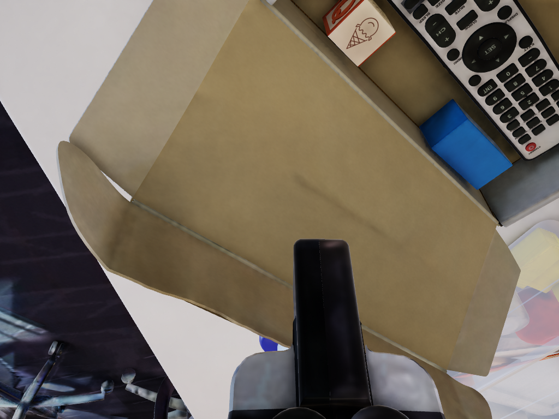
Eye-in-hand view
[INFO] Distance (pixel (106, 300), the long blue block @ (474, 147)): 1695 mm
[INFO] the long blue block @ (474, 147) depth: 294 mm
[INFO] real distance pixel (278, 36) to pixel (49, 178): 229 mm
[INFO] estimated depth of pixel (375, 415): 65 mm
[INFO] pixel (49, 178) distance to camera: 343 mm
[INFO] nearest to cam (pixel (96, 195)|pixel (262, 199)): pixel (96, 195)
